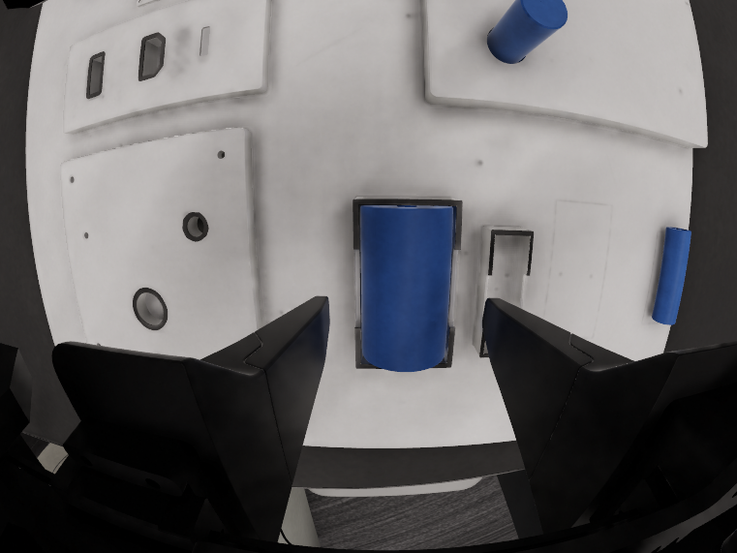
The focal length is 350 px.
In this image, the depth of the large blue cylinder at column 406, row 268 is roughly 11.3cm.
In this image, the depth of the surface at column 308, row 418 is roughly 8.7cm.
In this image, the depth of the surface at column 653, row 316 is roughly 14.6cm.
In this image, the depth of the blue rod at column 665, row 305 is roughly 13.7cm.
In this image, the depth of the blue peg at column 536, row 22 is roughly 7.6cm.
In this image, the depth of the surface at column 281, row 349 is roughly 6.9cm.
